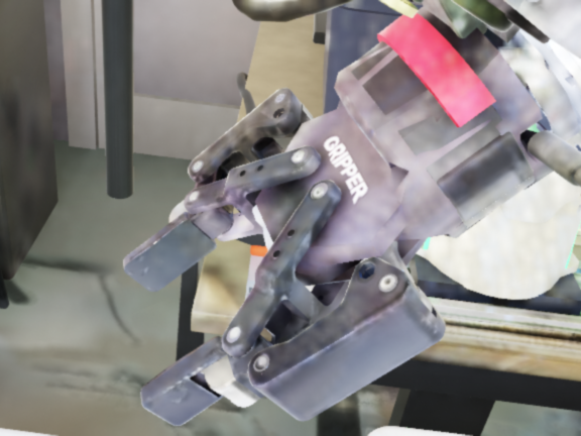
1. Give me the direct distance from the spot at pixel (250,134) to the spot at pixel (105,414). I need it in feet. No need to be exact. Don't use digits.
four feet
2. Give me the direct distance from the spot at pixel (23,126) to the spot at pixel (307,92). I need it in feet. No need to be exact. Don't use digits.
three feet
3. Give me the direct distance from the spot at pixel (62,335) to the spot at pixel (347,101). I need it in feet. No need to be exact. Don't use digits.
five feet
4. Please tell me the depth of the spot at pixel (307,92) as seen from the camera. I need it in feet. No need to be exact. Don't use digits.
four feet
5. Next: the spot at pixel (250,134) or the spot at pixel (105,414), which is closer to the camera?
the spot at pixel (250,134)
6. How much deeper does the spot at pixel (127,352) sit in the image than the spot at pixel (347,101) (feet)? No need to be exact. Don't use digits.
five feet
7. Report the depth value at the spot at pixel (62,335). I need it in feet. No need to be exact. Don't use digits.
five feet
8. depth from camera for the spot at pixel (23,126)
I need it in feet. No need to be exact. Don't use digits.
six feet
